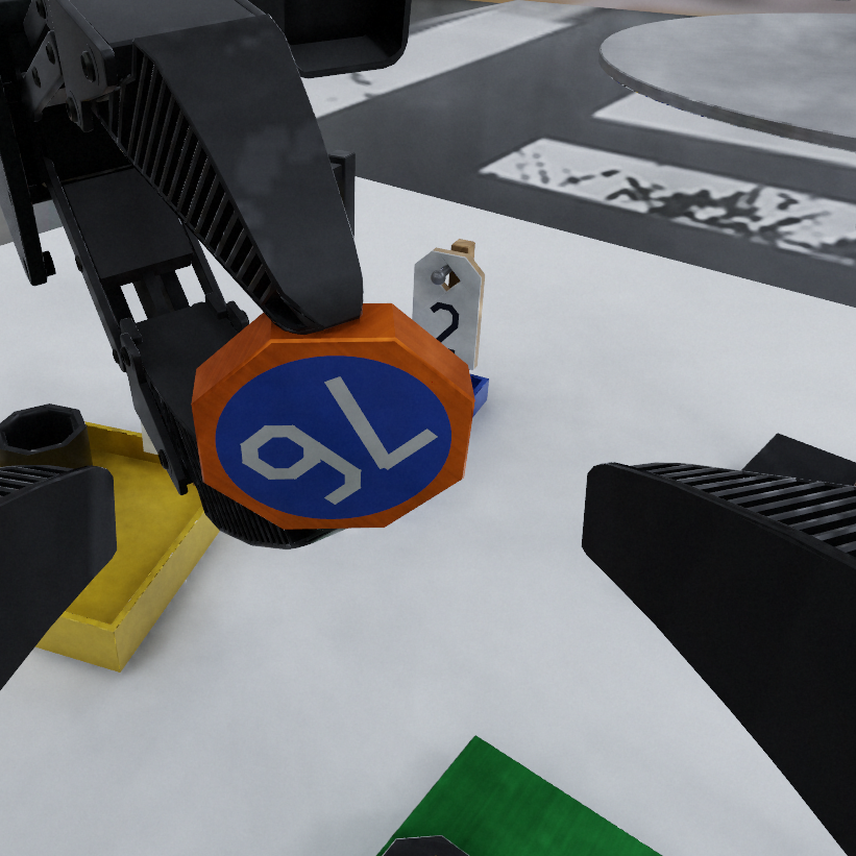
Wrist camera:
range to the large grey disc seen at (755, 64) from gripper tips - 7 inches
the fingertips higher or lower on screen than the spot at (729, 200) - lower
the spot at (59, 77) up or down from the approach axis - up
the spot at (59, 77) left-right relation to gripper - left
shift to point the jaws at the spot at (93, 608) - left: 4 inches, then down: 5 inches
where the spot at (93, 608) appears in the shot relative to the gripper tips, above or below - below
